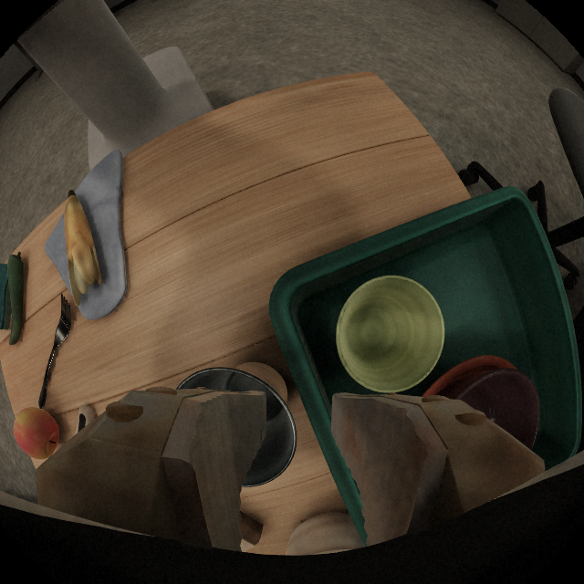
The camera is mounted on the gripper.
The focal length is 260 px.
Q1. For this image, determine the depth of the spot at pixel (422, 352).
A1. 18.0 centimeters

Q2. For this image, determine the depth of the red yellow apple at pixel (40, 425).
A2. 18.2 centimeters

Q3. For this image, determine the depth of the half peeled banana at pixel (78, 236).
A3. 21.6 centimeters

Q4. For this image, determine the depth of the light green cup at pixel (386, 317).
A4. 22.4 centimeters

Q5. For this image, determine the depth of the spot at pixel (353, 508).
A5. 13.9 centimeters

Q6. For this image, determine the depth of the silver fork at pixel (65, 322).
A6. 24.1 centimeters

